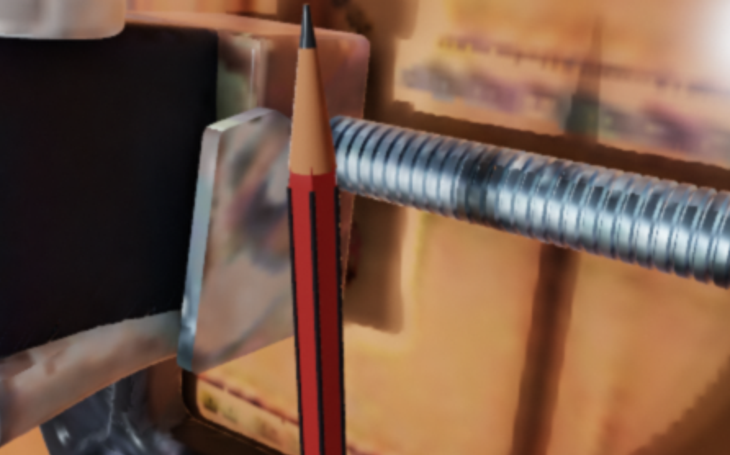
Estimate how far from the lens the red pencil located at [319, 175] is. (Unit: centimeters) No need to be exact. Roughly 11 centimeters
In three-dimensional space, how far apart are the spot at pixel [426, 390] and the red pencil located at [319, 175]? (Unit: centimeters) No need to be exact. Roughly 8 centimeters
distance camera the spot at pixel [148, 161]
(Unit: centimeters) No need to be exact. Roughly 15 centimeters
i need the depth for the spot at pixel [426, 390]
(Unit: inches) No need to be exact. Roughly 7 inches
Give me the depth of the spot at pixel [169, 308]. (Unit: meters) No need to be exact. Roughly 0.15 meters
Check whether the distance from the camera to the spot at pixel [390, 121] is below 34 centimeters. Yes
